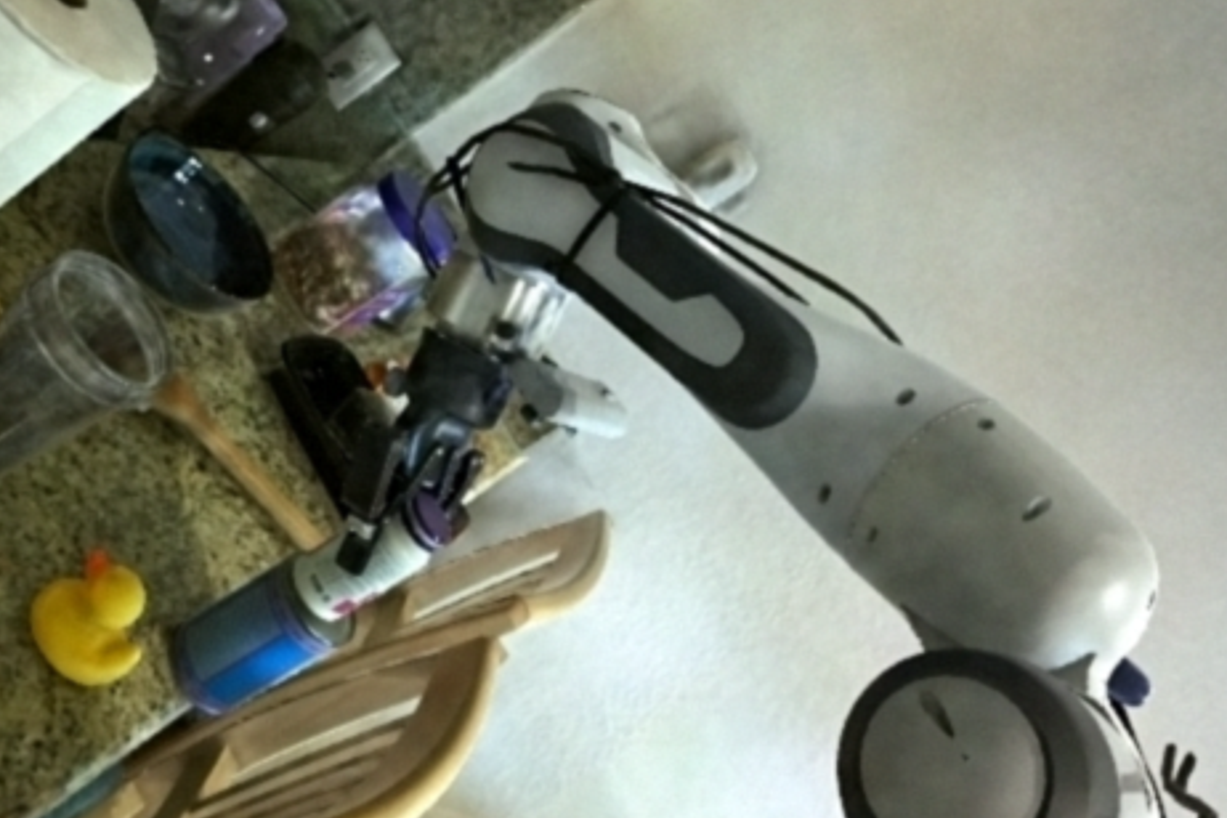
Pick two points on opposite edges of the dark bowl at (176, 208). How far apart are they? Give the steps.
True span ≈ 17.7 cm
Edge pixels: (117, 164), (254, 302)
Apparent span = √((254 − 117)² + (302 − 164)²) = 194 px
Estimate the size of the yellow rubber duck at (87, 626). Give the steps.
True span ≈ 7.3 cm
Edge pixels: (51, 663), (137, 577)
Apparent span = √((137 − 51)² + (663 − 577)²) = 122 px
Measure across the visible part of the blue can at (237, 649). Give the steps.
True span ≈ 11.3 cm
Edge pixels: (178, 687), (308, 605)
Apparent span = √((308 − 178)² + (687 − 605)²) = 154 px
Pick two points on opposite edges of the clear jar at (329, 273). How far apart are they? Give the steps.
True span ≈ 14.7 cm
Edge pixels: (290, 300), (398, 228)
Apparent span = √((398 − 290)² + (300 − 228)²) = 130 px
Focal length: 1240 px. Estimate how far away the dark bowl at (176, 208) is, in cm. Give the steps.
Distance from the camera = focal length × true span ÷ apparent span = 1240 × 17.7 ÷ 194 = 113.1 cm
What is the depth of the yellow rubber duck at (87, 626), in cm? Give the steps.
Distance from the camera = focal length × true span ÷ apparent span = 1240 × 7.3 ÷ 122 = 74.2 cm
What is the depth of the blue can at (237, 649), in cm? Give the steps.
Distance from the camera = focal length × true span ÷ apparent span = 1240 × 11.3 ÷ 154 = 91.0 cm
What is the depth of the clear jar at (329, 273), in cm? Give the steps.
Distance from the camera = focal length × true span ÷ apparent span = 1240 × 14.7 ÷ 130 = 140.2 cm
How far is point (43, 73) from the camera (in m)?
0.619
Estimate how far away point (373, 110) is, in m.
1.747
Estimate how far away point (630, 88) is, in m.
1.665
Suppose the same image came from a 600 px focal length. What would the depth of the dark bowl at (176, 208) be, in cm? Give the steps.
Distance from the camera = focal length × true span ÷ apparent span = 600 × 17.7 ÷ 194 = 54.7 cm
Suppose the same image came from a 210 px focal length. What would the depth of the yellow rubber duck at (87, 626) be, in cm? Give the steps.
Distance from the camera = focal length × true span ÷ apparent span = 210 × 7.3 ÷ 122 = 12.6 cm
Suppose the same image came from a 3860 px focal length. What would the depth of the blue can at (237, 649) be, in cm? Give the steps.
Distance from the camera = focal length × true span ÷ apparent span = 3860 × 11.3 ÷ 154 = 283.2 cm
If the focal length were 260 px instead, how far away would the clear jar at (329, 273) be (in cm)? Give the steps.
Distance from the camera = focal length × true span ÷ apparent span = 260 × 14.7 ÷ 130 = 29.4 cm
